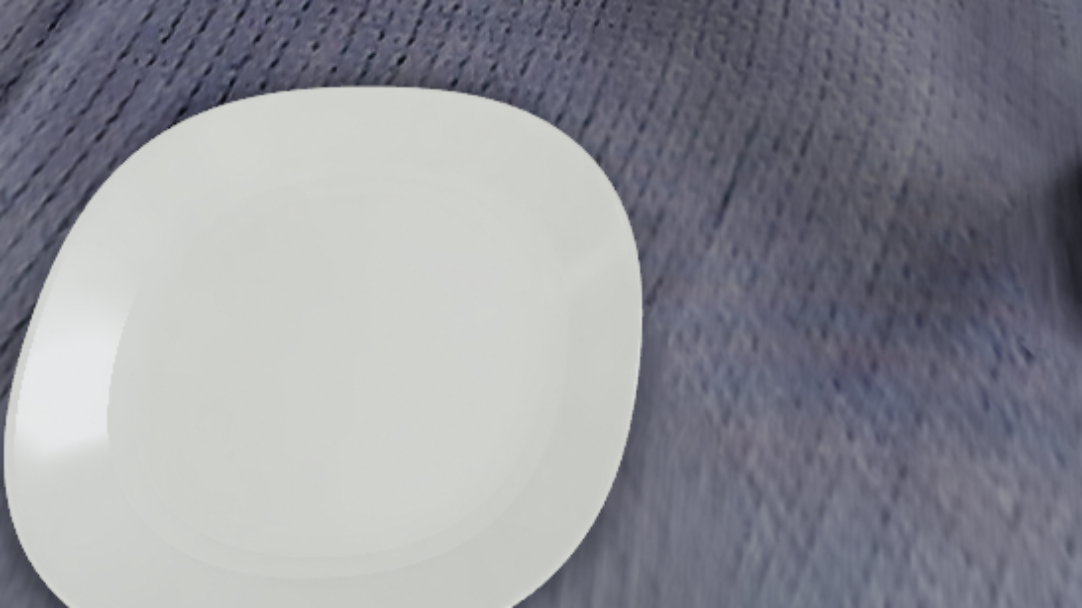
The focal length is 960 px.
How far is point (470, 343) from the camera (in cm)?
33.5
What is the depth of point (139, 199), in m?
0.336
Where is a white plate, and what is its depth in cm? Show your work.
Position in the image: (391, 286)
Endpoints: (13, 374), (638, 374)
Apparent size = 638 - 13 = 625 px
Real size ≈ 20.2 cm
Distance = focal length * real size / apparent size = 960 * 20.2 / 625 = 31.0 cm
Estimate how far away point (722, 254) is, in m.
0.359
